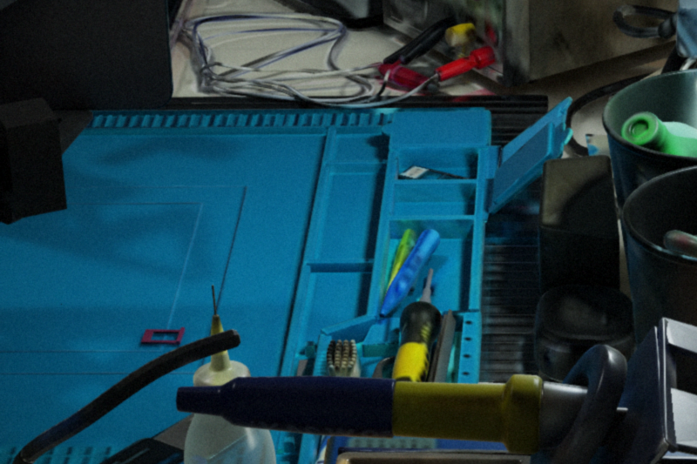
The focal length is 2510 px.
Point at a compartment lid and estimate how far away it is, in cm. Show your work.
Position in the image: (536, 150)
Edge pixels: (489, 198), (568, 128)
Size in the image = √((568 - 489)² + (198 - 128)²) = 106 px
Real size ≈ 5.4 cm
Distance from the camera = focal length · real size / size in the image = 2510 · 5.4 / 106 = 127.9 cm
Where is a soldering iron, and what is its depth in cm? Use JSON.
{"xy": [307, 406], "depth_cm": 80.1}
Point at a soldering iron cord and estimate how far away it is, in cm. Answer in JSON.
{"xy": [224, 343], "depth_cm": 79.1}
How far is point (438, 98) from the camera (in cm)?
142.6
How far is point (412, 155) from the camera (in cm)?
133.6
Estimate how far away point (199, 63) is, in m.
1.475
